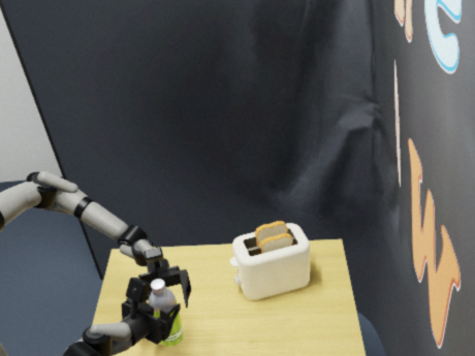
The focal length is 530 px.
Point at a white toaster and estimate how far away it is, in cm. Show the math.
Position in the image: (281, 276)
Edges: (236, 270), (309, 251)
Size in the image = √((309 − 236)² + (270 − 251)²) = 75 px
Physical size ≈ 21.3 cm
Distance = focal length × physical size ÷ size in the image = 530 × 21.3 ÷ 75 = 150.5 cm
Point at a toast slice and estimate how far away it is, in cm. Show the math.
Position in the image: (271, 244)
Edges: (260, 246), (292, 238)
Size in the image = √((292 − 260)² + (246 − 238)²) = 33 px
Physical size ≈ 9.3 cm
Distance = focal length × physical size ÷ size in the image = 530 × 9.3 ÷ 33 = 149.4 cm
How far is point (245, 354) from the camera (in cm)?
142.5
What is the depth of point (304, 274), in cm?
153.6
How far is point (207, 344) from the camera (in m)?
1.47
